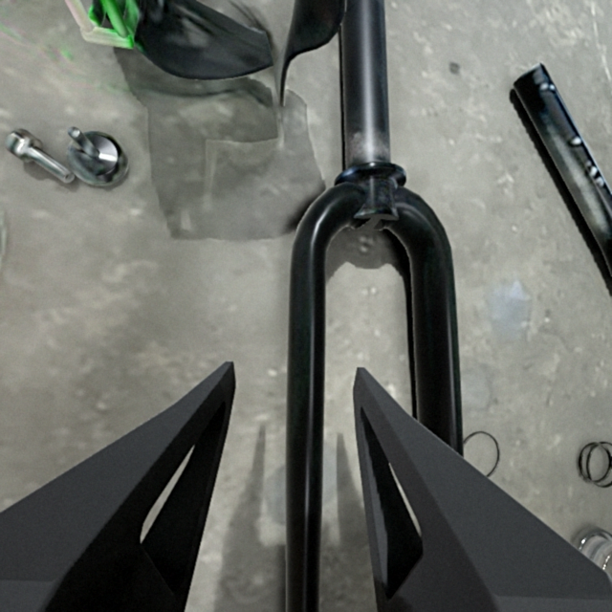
The real-world distance between the black bicycle fork @ (358,207) and the long black tube @ (559,134) is approximately 205 mm.
The estimated depth of the spot at (579,414) from the camera is 245 mm.
The black bicycle fork @ (358,207) appears at a camera distance of 169 mm.
The silver metal hardware @ (89,148) has a depth from the camera of 159 mm.
The silver metal hardware @ (89,148) and the bolt @ (15,141) are 35 mm apart.
The nearer to the camera, of the bolt @ (15,141) and the spot at (156,563), is the spot at (156,563).
Of the long black tube @ (559,134) and the spot at (354,602), the shallower in depth is the spot at (354,602).
Comparing the spot at (535,15) with the spot at (68,428), the object at greater depth is the spot at (535,15).
